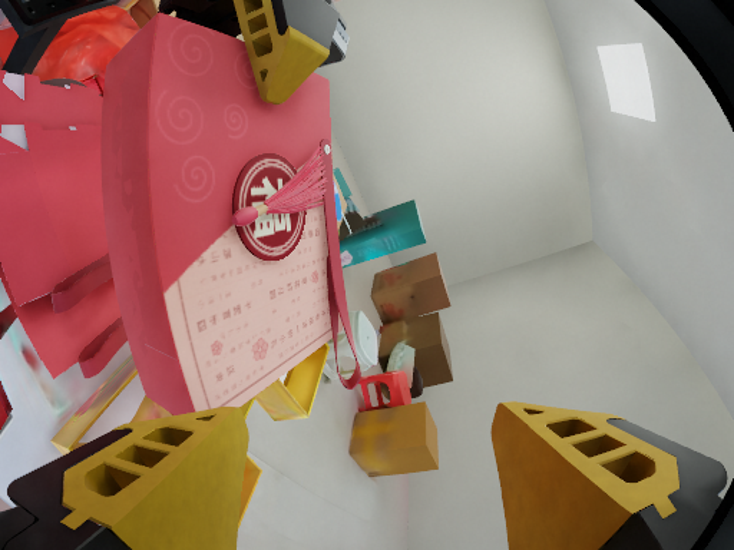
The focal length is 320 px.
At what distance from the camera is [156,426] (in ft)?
0.207

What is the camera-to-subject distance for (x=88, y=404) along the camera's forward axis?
0.170 m

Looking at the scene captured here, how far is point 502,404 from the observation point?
84 millimetres

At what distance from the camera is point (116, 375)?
20.2 cm

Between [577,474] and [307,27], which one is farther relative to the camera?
[307,27]

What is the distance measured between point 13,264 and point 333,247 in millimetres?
225

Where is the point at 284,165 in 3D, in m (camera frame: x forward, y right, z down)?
(0.156, -0.042, -0.056)

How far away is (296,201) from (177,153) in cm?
7.1

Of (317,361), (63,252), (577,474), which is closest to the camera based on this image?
(577,474)

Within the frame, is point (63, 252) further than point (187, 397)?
Yes

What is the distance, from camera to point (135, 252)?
0.106 meters

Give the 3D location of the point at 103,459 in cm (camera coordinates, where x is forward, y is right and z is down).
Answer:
(4.2, -5.3, 3.7)

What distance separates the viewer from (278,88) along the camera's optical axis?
0.437 ft

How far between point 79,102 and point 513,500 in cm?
45.1

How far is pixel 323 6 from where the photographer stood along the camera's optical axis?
12.6cm

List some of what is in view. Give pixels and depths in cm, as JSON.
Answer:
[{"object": "red plastic stool", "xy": [403, 393], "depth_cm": 187.7}, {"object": "red gift bag", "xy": [238, 298], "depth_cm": 13.8}, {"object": "green box", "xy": [400, 234], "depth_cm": 205.3}, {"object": "yellow box", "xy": [91, 413], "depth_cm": 15.6}, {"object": "carton", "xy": [392, 436], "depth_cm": 156.5}]

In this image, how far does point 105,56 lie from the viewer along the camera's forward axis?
45.7 cm

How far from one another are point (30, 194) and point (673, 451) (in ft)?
1.136
